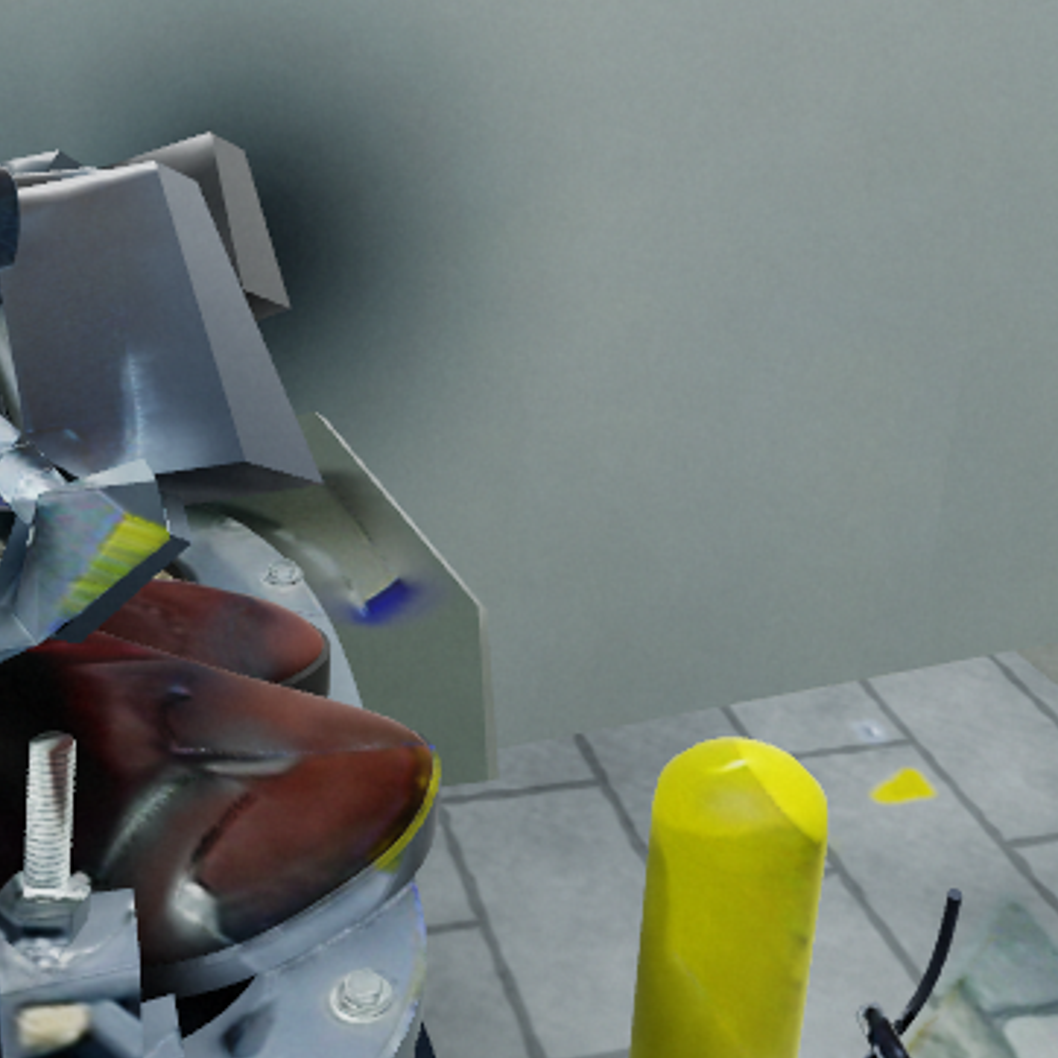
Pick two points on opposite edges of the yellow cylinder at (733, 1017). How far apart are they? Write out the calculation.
Physical span ≈ 8.2 cm
Edge pixels: (634, 1006), (803, 1025)
Span in the image = √((803 - 634)² + (1025 - 1006)²) = 170 px
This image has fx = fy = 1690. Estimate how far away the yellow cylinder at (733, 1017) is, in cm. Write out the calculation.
Distance from the camera = focal length × physical span / span in the image = 1690 × 8.2 / 170 = 81.5 cm
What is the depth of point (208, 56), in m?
1.033
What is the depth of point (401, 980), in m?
0.520
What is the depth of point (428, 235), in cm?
112.5
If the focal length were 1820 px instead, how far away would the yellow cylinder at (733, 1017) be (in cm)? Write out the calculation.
Distance from the camera = focal length × physical span / span in the image = 1820 × 8.2 / 170 = 87.8 cm
